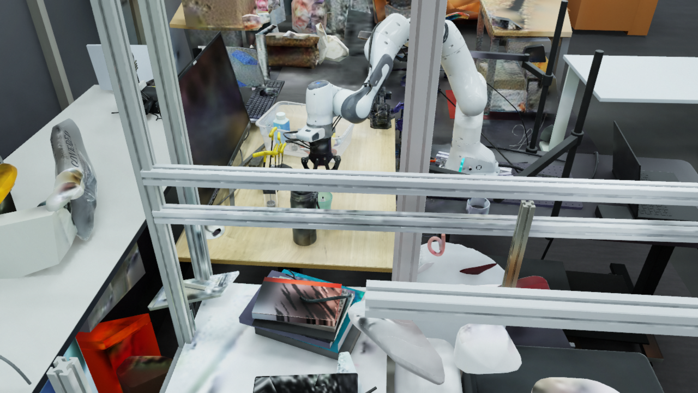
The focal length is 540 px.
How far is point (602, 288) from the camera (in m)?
2.59
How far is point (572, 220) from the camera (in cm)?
123.9
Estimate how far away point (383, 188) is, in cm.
120.5
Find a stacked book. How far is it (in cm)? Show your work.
Position in the image: (286, 302)
Endpoints: (257, 297), (339, 305)
Apparent size = √((339 - 257)² + (305 - 297)²) = 82 px
True size ≈ 22.8 cm
Distance = focal length × true size / apparent size = 540 × 22.8 / 82 = 150.1 cm
